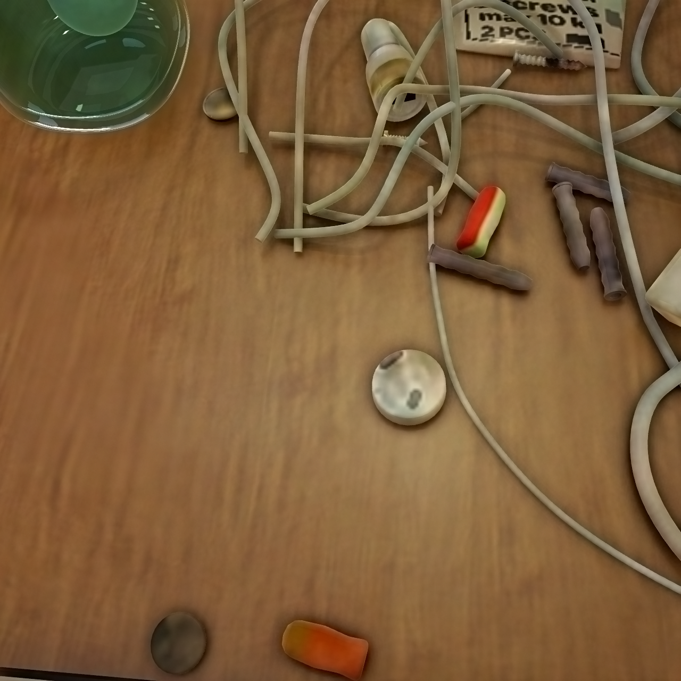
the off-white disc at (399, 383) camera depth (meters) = 0.225
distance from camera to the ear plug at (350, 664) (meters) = 0.191
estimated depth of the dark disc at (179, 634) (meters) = 0.207
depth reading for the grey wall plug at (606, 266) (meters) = 0.238
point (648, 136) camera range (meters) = 0.266
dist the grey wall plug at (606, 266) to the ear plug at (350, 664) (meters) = 0.160
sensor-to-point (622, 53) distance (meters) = 0.284
